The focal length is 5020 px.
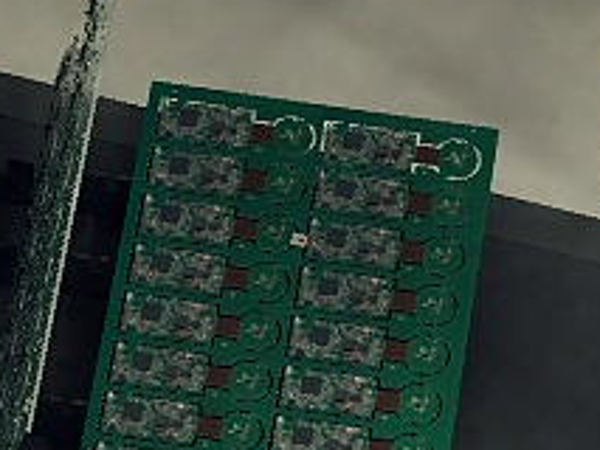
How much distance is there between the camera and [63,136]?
6.043ft

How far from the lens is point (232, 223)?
188.7cm

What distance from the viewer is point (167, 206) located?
6.195 feet

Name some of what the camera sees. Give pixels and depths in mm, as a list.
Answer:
- green circuit board panel [319,392]: 1852 mm

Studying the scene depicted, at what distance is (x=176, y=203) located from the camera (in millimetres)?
1890

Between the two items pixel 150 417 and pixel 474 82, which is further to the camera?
pixel 474 82

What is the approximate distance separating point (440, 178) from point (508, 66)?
267 mm

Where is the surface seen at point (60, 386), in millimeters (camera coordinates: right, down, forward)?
(-90, 61, 1891)

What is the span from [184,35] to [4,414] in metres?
0.400

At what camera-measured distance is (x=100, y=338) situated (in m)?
1.898

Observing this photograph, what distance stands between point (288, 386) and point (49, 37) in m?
0.351

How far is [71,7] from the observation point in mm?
2167

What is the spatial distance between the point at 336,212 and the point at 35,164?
0.127 metres

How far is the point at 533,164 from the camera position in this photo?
6.996ft

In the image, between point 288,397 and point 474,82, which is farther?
point 474,82

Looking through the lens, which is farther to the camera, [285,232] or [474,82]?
[474,82]

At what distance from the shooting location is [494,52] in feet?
7.085

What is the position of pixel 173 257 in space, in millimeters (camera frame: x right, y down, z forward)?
(-47, 12, 1878)
